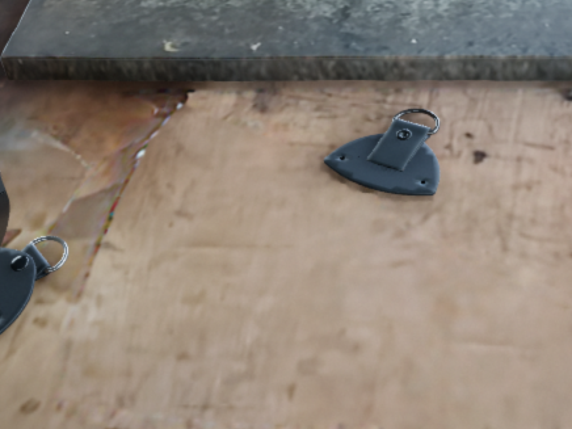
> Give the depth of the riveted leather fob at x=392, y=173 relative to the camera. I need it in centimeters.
56.7
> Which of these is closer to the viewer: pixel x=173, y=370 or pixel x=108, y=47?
pixel x=173, y=370
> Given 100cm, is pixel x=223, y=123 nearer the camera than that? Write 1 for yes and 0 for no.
1
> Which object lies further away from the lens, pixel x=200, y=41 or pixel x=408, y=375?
pixel x=200, y=41
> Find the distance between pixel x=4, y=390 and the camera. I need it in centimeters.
51.1
